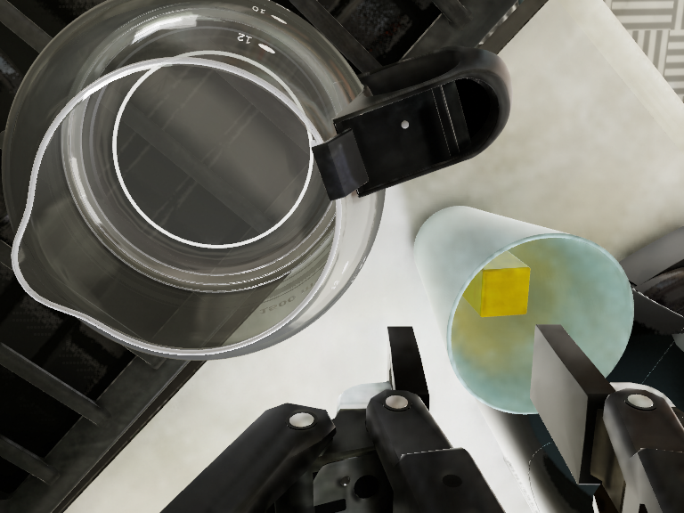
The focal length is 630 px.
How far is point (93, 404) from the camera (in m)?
0.368
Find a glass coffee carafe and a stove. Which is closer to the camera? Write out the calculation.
Glass coffee carafe: pixel (213, 201), depth ≈ 33.6 cm
Stove: pixel (44, 480), depth ≈ 37.8 cm
Comparison: 33.6 < 37.8
Closer to the camera: glass coffee carafe
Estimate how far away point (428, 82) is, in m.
0.205
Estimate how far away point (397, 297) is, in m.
0.409
